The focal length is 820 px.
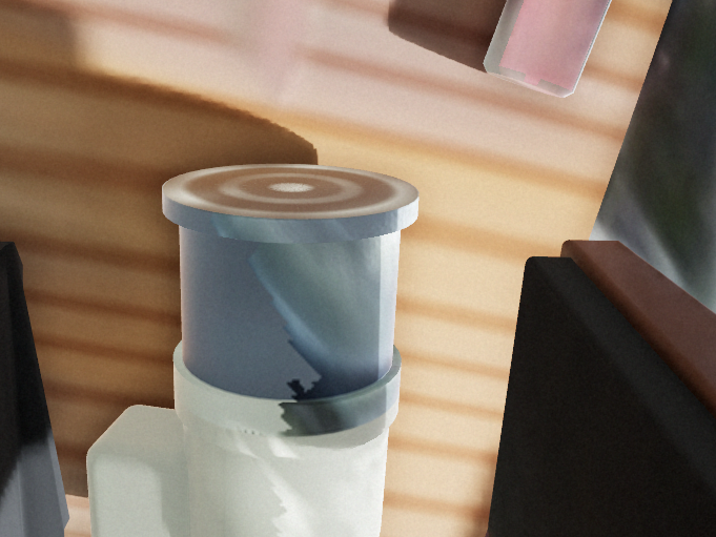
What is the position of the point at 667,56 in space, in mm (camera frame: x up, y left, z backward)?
(22, -32, -87)

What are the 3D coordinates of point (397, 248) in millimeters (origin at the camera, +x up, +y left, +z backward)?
(2, -4, -76)

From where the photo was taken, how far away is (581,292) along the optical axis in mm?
54

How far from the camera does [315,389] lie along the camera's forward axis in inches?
2.84

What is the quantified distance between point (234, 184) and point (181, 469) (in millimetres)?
29

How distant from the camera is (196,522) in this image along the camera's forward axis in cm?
8.1

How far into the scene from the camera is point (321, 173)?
0.083 metres

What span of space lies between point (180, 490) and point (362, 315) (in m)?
0.027

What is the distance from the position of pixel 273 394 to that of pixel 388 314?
0.013m

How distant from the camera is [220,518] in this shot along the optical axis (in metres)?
0.077

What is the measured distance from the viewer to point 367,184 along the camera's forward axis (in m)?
0.079

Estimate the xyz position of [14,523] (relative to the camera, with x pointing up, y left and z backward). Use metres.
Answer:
(-0.018, 0.025, -0.057)

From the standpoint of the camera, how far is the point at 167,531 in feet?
0.270

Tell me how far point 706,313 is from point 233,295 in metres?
0.037

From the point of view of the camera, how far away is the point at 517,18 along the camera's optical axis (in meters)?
0.081

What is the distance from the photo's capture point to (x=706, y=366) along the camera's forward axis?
43 millimetres

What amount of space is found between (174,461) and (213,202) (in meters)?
0.028
